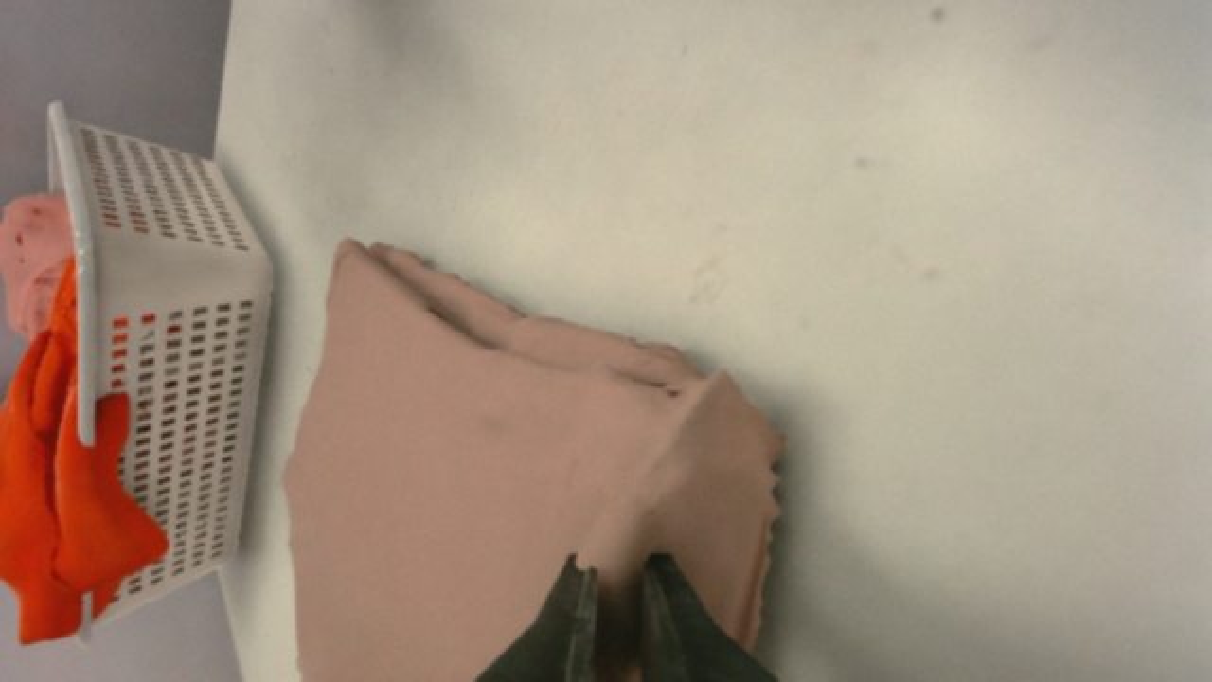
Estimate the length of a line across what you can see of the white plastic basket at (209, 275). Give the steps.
True size ≈ 34.5 cm
Edge pixels: (155, 144), (181, 585)
Size in the image = √((181 - 155)² + (585 - 144)²) = 442 px
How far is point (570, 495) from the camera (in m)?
0.130
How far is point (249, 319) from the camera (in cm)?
43.8
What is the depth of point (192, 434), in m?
0.449
